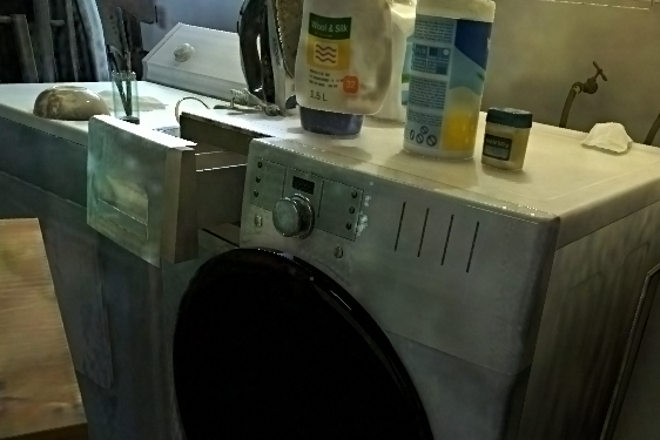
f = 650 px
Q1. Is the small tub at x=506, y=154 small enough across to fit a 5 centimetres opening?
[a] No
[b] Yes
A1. a

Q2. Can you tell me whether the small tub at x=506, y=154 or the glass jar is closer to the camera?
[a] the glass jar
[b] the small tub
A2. b

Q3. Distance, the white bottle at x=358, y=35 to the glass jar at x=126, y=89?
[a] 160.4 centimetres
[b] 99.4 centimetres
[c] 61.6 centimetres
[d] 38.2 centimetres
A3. c

